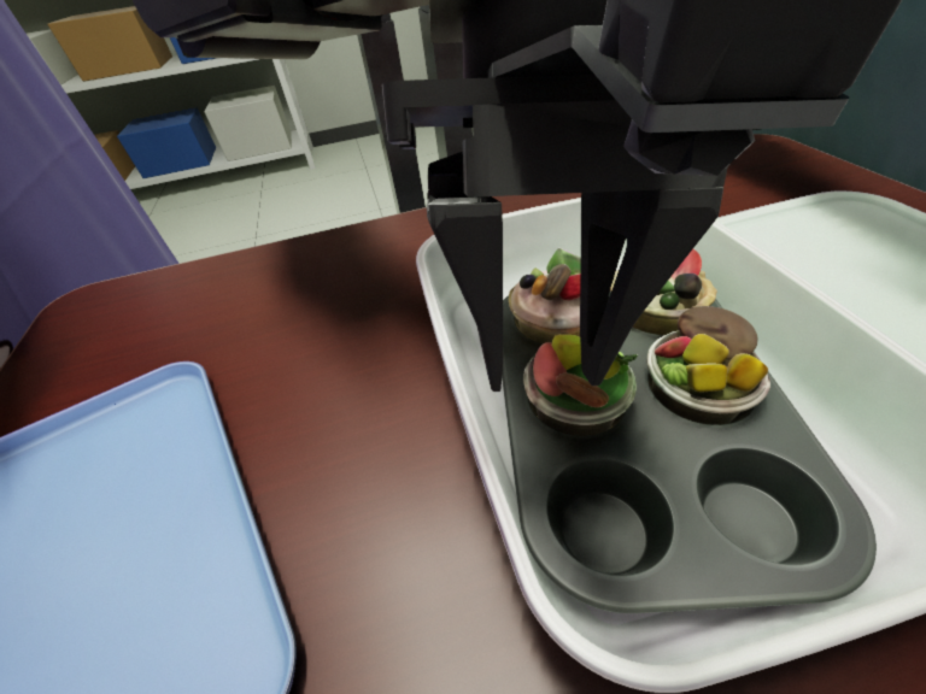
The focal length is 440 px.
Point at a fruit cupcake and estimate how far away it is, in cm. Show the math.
Location: (716, 359)
Edge pixels: (673, 331), (750, 408)
Apparent size = sqrt((750 - 673)**2 + (408 - 331)**2) = 109 px
Actual size ~ 6.7 cm
Distance = focal length * actual size / apparent size = 440 * 6.7 / 109 = 27.0 cm
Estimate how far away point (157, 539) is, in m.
0.289
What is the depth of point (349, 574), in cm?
26.3
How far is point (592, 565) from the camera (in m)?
0.248
